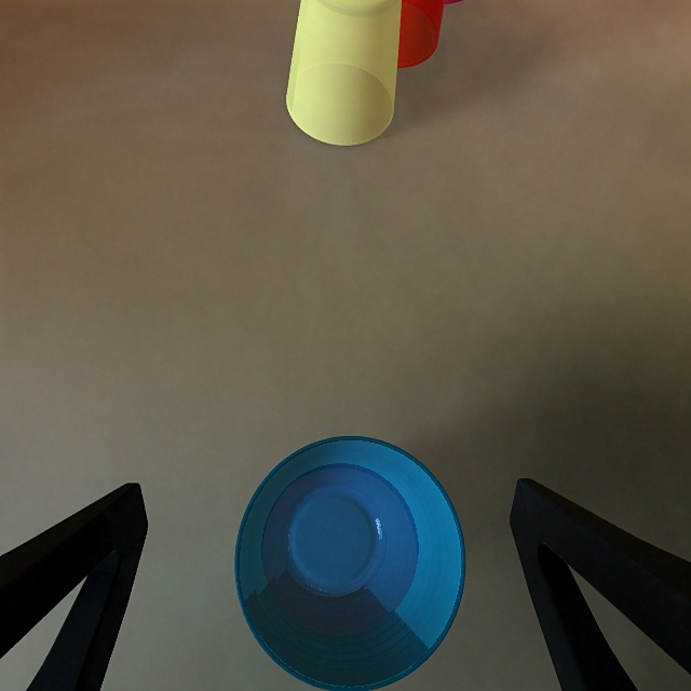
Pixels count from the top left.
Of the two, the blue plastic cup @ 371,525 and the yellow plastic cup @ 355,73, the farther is the yellow plastic cup.
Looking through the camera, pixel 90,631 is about 3.5in away.
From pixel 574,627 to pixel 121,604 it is 3.6in.
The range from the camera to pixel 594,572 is 3.2in.
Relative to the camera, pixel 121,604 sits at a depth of 3.8in.
